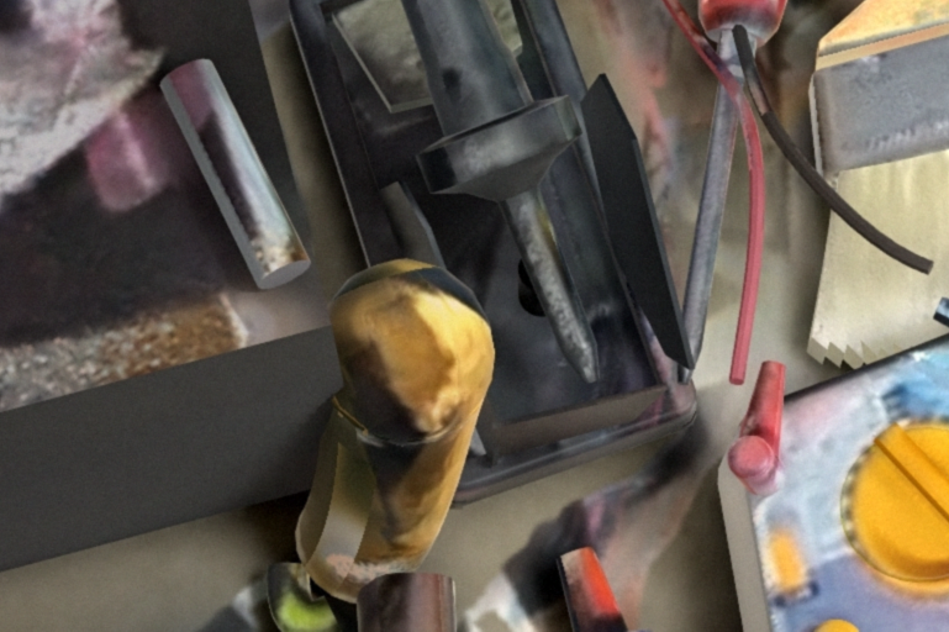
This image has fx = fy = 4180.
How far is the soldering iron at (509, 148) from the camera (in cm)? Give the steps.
Physical size ≈ 3.9 cm
Endpoints: (418, 162), (576, 138)
Size in the image = √((576 - 418)² + (162 - 138)²) = 160 px
Distance from the camera = focal length · physical size / size in the image = 4180 · 3.9 / 160 = 101.9 cm
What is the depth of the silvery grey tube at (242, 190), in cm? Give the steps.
Physical size ≈ 5.4 cm
Endpoints: (181, 65), (287, 281)
Size in the image = √((287 - 181)² + (281 - 65)²) = 241 px
Distance from the camera = focal length · physical size / size in the image = 4180 · 5.4 / 241 = 93.7 cm
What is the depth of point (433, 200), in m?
1.077
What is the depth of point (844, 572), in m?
1.012
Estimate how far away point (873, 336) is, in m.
1.063
